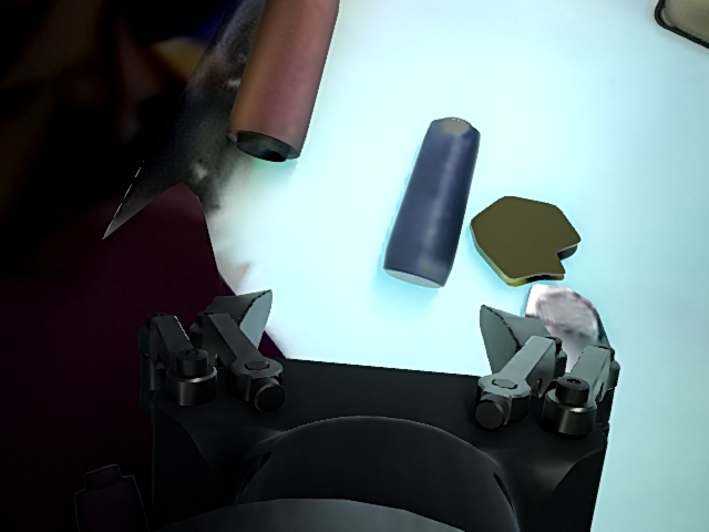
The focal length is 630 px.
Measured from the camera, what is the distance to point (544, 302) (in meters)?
0.41

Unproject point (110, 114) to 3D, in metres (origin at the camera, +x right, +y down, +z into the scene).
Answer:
(-0.159, -0.098, 0.412)

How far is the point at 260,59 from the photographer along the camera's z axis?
1.267 feet

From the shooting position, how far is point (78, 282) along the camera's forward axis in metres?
0.39

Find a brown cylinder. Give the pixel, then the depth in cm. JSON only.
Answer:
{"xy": [283, 125], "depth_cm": 38.2}

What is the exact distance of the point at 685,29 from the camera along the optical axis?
445mm

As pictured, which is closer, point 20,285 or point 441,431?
point 441,431

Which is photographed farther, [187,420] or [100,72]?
[100,72]

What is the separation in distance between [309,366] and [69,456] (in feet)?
0.94

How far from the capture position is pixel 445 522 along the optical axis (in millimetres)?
78

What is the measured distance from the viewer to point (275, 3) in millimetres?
392

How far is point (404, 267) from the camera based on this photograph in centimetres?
38.2

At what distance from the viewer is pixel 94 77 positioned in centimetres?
41.1

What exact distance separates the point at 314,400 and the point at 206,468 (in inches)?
1.04

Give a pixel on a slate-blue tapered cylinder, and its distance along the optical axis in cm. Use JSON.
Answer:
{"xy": [440, 214], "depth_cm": 38.5}

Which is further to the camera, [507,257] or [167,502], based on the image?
[507,257]

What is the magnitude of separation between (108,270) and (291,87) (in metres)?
0.16

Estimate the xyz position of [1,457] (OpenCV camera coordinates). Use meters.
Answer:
(-0.207, 0.112, 0.372)
